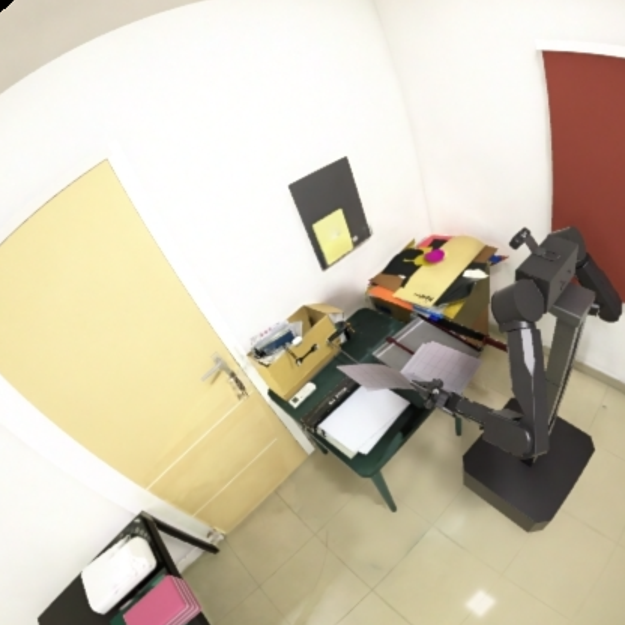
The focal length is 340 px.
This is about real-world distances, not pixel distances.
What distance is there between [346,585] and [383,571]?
228 mm

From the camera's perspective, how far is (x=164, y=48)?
1004 millimetres

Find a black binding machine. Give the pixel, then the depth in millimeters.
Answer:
[331, 404], 1399 millimeters

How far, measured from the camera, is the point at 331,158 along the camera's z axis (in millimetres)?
1662

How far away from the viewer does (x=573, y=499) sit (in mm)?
1289

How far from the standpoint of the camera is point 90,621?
0.949 meters

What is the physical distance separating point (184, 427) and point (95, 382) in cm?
51.2

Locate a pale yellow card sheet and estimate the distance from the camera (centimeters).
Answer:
(427, 278), 184.0 centimeters

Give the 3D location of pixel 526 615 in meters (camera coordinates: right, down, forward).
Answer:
(1.038, 1.443, 0.937)

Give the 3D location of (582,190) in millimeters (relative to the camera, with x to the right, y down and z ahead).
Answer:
(1242, -652, 1203)

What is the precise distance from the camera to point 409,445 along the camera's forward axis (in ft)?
6.533

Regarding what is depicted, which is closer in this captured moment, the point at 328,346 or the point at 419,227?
the point at 328,346

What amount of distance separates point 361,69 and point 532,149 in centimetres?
99.9

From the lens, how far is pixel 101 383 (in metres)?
1.219

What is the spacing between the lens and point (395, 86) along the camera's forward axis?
5.709ft

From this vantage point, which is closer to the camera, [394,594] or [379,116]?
[394,594]

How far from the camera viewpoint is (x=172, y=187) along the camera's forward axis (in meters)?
1.245

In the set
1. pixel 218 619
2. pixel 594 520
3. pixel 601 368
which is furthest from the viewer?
pixel 601 368

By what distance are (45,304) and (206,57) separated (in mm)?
1138
